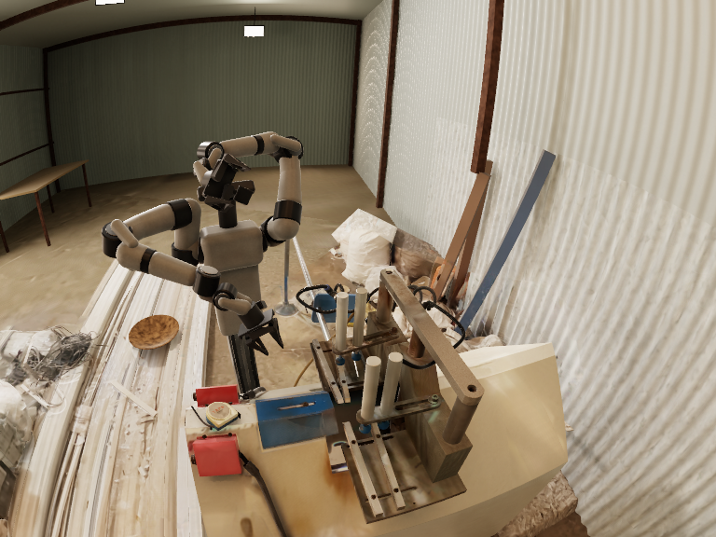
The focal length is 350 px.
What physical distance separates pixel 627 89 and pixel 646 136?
24.0 centimetres

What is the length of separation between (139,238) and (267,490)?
71.6 centimetres

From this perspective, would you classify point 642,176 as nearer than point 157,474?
Yes

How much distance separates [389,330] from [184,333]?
204.3cm

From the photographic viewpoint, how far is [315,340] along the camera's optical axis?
105.1cm

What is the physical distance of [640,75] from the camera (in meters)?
0.968

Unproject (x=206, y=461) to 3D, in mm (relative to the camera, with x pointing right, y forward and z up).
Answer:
(-324, 619, -412)

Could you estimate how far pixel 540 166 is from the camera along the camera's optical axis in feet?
5.385

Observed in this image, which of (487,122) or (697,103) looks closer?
(697,103)

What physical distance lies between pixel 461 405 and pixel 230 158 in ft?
2.414

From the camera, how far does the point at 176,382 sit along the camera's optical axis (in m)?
1.941

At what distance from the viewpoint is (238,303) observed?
801mm

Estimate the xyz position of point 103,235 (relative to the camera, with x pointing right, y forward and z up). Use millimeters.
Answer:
(-636, 710, 83)

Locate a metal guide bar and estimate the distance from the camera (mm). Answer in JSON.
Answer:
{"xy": [330, 381], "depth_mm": 906}

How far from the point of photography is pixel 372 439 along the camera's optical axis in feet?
2.523

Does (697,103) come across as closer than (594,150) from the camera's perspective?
Yes

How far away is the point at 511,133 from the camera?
2016 millimetres

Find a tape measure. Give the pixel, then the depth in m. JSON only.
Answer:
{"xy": [218, 412], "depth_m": 0.685}

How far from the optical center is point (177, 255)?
98.6 cm
